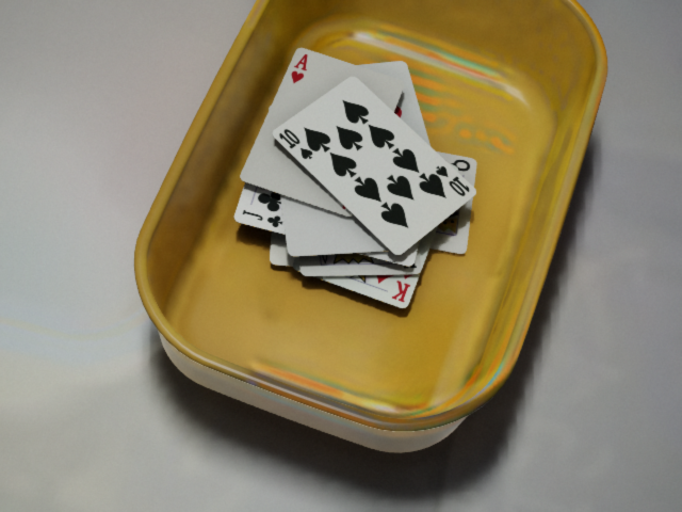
**I'd like the distance from the camera to the spot at pixel x=312, y=185. Roughly is fine. Spell it out.**
Sixty-seven centimetres.

**I'd like the distance from the camera to the spot at pixel x=471, y=244. Roughly is fine. Spell it out.**
Sixty-eight centimetres.

**I'd like the distance from the camera to the spot at pixel x=366, y=227. Roughly is fine. Spell it out.**
Sixty-six centimetres.

**I'd like the distance from the camera to the spot at pixel x=451, y=91. Roughly is fine. Spell it out.**
Seventy-three centimetres.

**I'd like the distance from the camera to the spot at pixel x=394, y=300. Roughly is fine. Spell it out.**
Sixty-five centimetres.

**I'd like the distance from the camera to the spot at pixel x=330, y=24. Roughly is fine. Spell it out.**
Seventy-four centimetres.

**what is distance of the spot at pixel x=190, y=207 to the camera
Roughly is fine. Spell it out.**
Sixty-four centimetres.

**How long would a straight line from the spot at pixel x=451, y=91 to the spot at pixel x=471, y=244 be? Roughly is fine. Spell it out.**
Nine centimetres.

